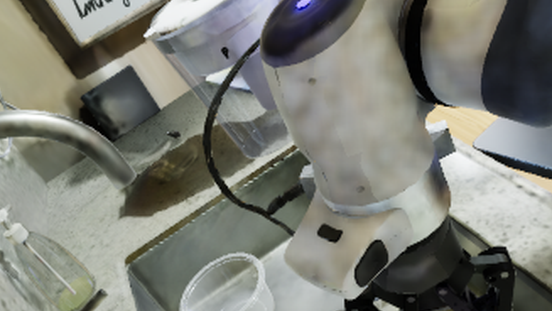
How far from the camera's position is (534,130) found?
2.438 ft

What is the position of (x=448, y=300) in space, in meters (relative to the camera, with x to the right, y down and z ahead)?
(0.137, 0.115, 0.489)

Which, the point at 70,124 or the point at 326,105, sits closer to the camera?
the point at 326,105

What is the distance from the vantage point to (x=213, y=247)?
38.32 inches

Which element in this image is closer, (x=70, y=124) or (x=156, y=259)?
(x=70, y=124)

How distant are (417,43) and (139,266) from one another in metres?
0.674

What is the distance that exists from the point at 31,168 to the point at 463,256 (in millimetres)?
1027

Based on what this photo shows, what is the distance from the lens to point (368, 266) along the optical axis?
1.326ft

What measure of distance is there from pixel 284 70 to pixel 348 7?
0.169ft

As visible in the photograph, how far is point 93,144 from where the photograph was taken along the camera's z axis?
558mm

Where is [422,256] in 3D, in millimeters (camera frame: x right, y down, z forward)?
(105, 72, 439)

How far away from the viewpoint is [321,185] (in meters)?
0.421

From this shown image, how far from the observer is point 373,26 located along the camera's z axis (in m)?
0.355

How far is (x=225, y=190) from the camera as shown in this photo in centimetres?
53.0

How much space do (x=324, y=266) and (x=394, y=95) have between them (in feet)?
0.403

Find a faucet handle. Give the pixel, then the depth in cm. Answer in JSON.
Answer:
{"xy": [95, 301], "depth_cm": 73.0}

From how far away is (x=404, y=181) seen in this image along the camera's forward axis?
396 millimetres

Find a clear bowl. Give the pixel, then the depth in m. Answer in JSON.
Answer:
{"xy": [237, 301], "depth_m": 0.961}

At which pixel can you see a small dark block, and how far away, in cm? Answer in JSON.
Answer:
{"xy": [129, 93], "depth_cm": 127.4}

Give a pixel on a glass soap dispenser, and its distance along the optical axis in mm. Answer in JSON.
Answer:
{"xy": [44, 259], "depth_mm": 825}
